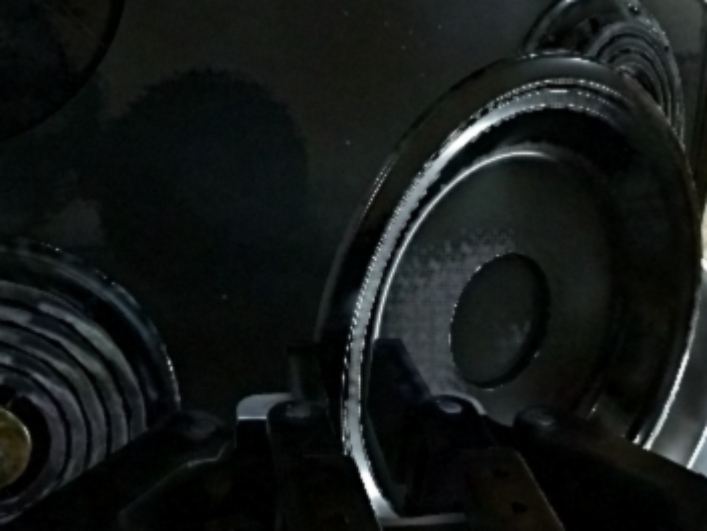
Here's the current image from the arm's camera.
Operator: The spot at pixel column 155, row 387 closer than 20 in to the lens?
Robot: yes
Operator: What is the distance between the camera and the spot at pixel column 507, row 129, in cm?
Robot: approx. 19.3 cm
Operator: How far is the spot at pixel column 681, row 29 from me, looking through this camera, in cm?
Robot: approx. 49.9 cm
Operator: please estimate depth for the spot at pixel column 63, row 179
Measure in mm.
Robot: approx. 288 mm
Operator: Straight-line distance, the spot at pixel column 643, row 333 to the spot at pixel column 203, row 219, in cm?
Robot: approx. 22.1 cm
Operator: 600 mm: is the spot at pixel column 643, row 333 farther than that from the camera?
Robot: no
